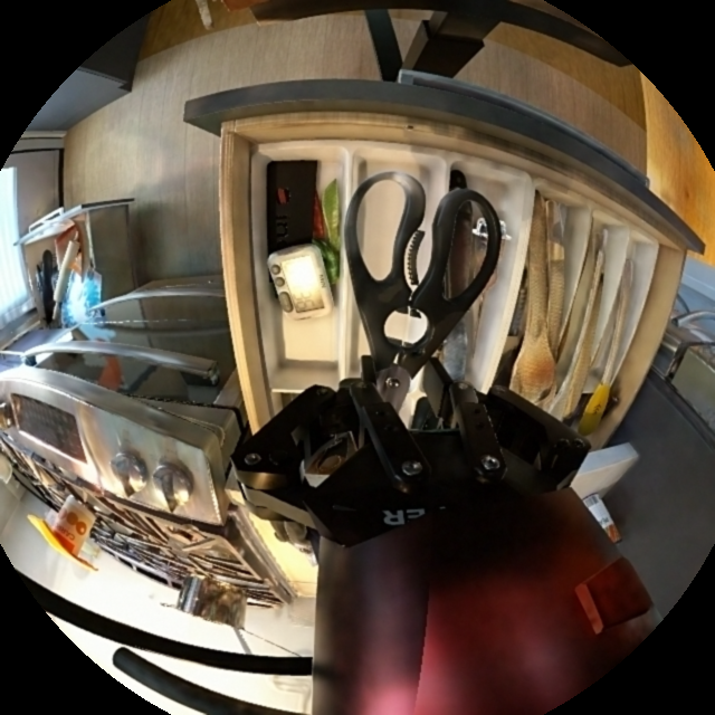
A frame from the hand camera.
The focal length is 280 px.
[request] Distance of the oven door at <197, 294> from the lens? Round it. Say it as you would aloud.
[reply] Fifty-nine centimetres.
[request] Distance of the tan wooden spoon at <535, 382> from the lens? Round it. Say it as you would aloud.
[reply] Thirty-two centimetres.
[request] Distance of the black handled scissors at <446, 317> from the lens? Round it. Say it as you would aloud.
[reply] Fifteen centimetres.
[request] Distance of the wooden utensil at <571, 407> from the lens? Round it. Say it as you would aloud.
[reply] Thirty-five centimetres.
[request] Distance of the drawer at <581, 161> from the lens? Round it. Say it as you would aloud.
[reply] Fourteen centimetres.
[request] Distance of the surface at <582, 303> from the lens? Round it. Say it as you would aloud.
[reply] Thirty-two centimetres.
[request] depth of the steel pot at <202, 601>
Round it. Say it as you would aloud.
[reply] Thirty-four centimetres.
